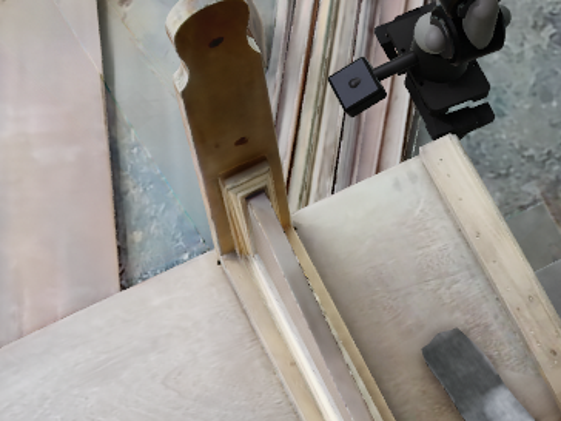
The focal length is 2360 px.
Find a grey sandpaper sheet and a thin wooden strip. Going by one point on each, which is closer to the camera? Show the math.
Grey sandpaper sheet: pixel (484, 401), depth ≈ 200.5 cm
Thin wooden strip: pixel (318, 48), depth ≈ 296.2 cm
Compare the depths: 200.5 < 296.2
Answer: grey sandpaper sheet
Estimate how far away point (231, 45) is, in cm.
173.8
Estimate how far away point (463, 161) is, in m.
2.08
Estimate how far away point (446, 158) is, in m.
2.08
